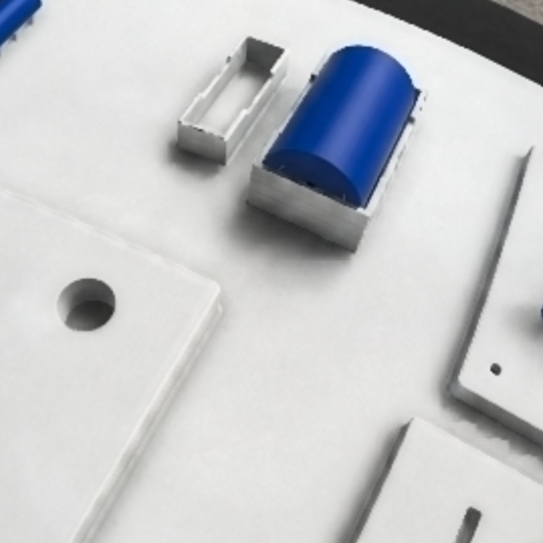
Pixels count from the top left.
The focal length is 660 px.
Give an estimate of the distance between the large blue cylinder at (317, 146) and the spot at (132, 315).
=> Measured in 3D, the distance from the large blue cylinder at (317, 146) to the spot at (132, 315) is 2.8 inches.
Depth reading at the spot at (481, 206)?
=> The spot at (481, 206) is at a depth of 9.1 inches.
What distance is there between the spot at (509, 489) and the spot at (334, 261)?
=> The vector from the spot at (509, 489) to the spot at (334, 261) has a length of 3.5 inches.
